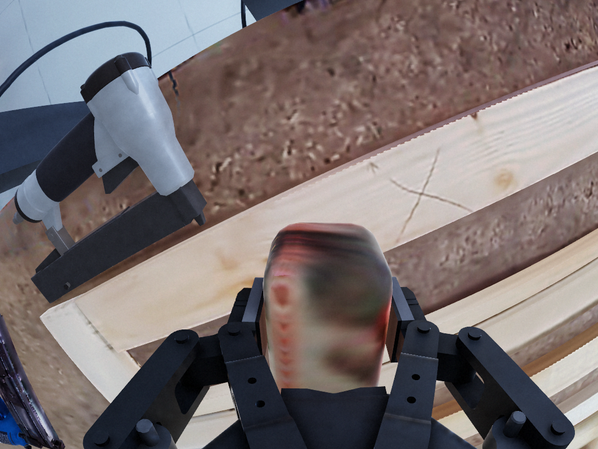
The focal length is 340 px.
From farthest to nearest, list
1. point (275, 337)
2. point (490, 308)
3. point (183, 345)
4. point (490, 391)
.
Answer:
point (490, 308)
point (275, 337)
point (183, 345)
point (490, 391)

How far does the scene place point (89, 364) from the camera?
31.0 cm

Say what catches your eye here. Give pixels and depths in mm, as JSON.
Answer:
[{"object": "black hose", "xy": [50, 47], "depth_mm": 446}, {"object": "light wooden strip", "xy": [520, 329], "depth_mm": 268}]

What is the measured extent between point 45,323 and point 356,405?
0.363 meters

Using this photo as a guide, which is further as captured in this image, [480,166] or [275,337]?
[480,166]

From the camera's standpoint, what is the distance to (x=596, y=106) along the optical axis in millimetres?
202

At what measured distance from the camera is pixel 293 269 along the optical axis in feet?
0.400

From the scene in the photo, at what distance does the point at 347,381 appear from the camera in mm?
134

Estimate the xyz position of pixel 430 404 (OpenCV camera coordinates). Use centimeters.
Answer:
(3.4, 4.7, 7.6)

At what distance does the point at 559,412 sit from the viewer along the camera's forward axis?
0.068 meters

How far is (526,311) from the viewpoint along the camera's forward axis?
0.260 metres

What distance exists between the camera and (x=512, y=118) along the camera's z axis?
0.696 feet

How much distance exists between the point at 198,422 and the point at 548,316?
0.377 metres

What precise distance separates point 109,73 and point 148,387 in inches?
7.41

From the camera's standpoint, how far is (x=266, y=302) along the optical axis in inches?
5.04

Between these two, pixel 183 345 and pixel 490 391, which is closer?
pixel 490 391

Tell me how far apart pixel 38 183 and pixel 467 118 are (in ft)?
1.092

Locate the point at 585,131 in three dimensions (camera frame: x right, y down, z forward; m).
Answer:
(0.240, -0.079, 0.210)
